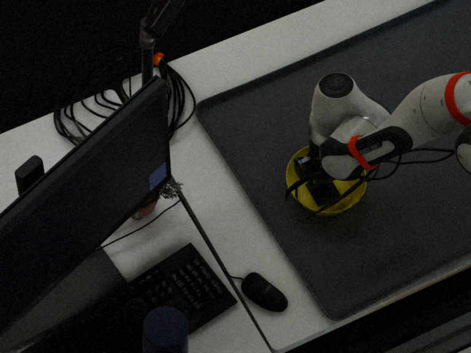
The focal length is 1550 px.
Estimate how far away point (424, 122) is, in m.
2.898
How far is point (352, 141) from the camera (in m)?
3.023
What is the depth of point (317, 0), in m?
4.642
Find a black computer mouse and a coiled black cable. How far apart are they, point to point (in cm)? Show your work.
Black computer mouse: pixel (258, 295), depth ≈ 327.4 cm
Coiled black cable: pixel (119, 62), depth ≈ 356.8 cm
Gap across the image ≈ 60.4 cm
Depth gap = 356.8 - 327.4 = 29.4 cm
Straight-line distance = √(gap across the image² + depth gap²) = √(60.4² + 29.4²) = 67.2 cm
